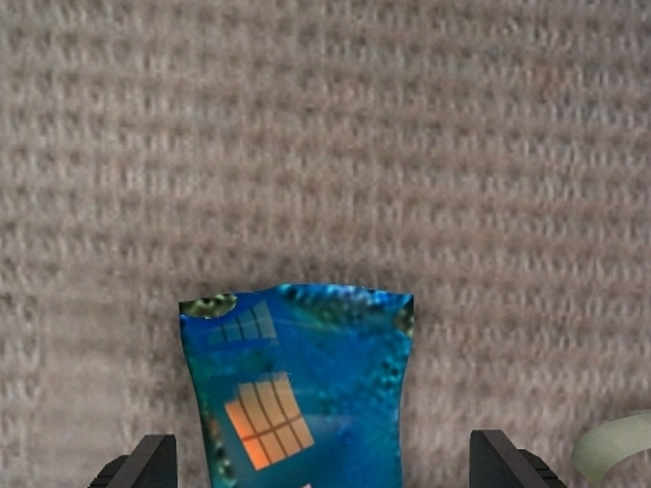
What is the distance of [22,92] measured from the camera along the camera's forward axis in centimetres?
16.4

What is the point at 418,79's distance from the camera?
0.548ft

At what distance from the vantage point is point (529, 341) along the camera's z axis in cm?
17.3

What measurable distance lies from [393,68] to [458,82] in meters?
0.020

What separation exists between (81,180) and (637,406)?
180 millimetres

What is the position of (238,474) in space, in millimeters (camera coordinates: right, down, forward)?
(-24, 63, 155)

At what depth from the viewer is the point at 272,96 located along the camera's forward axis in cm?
16.6

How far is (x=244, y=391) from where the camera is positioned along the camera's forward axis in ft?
0.503

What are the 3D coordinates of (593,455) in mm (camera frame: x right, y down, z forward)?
(77, 61, 164)

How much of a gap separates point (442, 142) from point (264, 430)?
96 mm

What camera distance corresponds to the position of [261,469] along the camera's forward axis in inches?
6.03

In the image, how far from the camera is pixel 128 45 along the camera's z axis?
0.537ft

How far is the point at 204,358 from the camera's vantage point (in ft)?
0.520

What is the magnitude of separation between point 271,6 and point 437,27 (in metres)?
0.048
